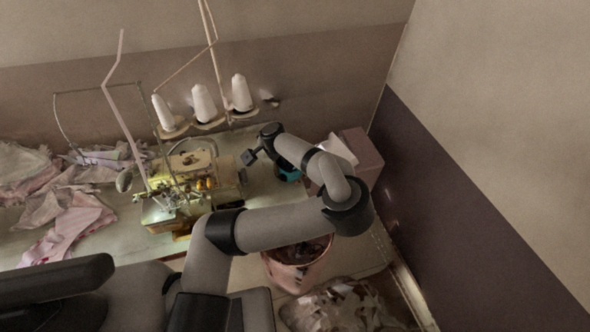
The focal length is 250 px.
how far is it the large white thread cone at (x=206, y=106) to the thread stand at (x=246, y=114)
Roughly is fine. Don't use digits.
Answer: Sixteen centimetres.
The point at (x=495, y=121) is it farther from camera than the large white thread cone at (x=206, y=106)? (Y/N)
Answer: N.
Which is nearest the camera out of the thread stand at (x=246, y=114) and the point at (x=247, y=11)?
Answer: The point at (x=247, y=11).
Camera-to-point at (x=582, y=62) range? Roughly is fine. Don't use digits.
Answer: Fifty-five centimetres.
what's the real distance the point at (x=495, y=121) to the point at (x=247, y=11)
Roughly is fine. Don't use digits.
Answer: Eighty-seven centimetres.
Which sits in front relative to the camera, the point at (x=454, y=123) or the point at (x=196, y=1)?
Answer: The point at (x=196, y=1).
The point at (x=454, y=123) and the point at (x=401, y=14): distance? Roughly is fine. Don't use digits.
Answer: Forty-eight centimetres.
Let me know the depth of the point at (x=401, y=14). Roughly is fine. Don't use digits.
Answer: Ninety-nine centimetres.
